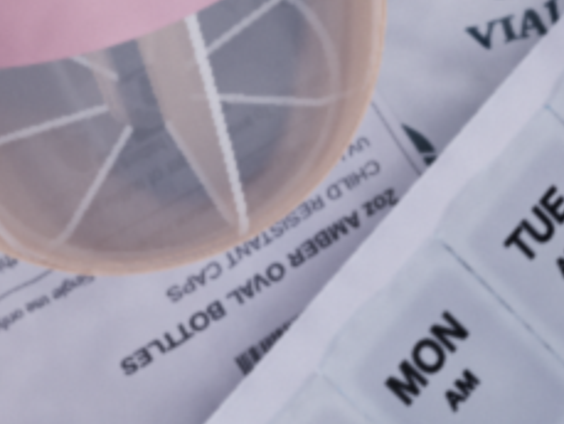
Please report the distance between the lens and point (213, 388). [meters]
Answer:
I'd estimate 0.22 m.
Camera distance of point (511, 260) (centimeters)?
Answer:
Close to 19 cm.
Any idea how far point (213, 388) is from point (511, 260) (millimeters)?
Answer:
Somewhere around 58 mm.
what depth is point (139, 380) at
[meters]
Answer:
Around 0.22 m.
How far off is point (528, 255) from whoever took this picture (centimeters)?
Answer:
Its depth is about 19 cm.
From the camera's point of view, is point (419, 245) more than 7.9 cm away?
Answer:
yes
